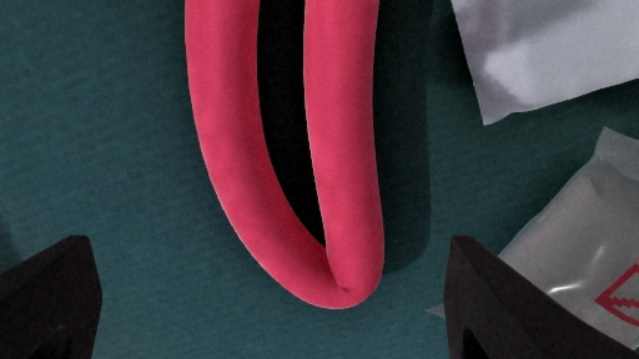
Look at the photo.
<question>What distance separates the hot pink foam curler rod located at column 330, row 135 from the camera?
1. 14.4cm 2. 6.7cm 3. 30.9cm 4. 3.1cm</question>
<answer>1</answer>
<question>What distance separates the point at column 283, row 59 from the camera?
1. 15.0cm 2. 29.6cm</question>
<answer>1</answer>
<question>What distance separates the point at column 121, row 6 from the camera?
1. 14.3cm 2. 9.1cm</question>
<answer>1</answer>
